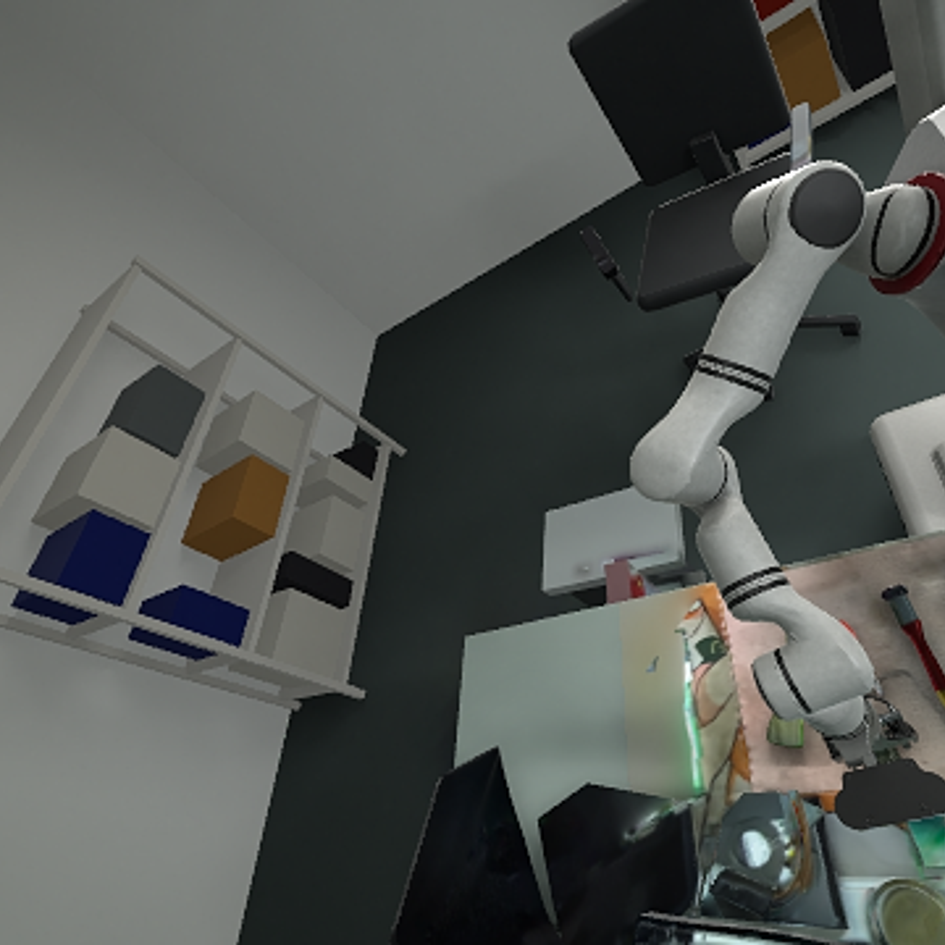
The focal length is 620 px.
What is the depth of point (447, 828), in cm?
86.8
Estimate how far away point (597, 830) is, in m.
0.887
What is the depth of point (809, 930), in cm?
71.4
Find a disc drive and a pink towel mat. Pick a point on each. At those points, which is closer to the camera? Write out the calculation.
Disc drive: pixel (791, 888), depth: about 72.2 cm
Pink towel mat: pixel (830, 584), depth: about 87.9 cm
Comparison: 72.2 < 87.9
Closer to the camera: disc drive
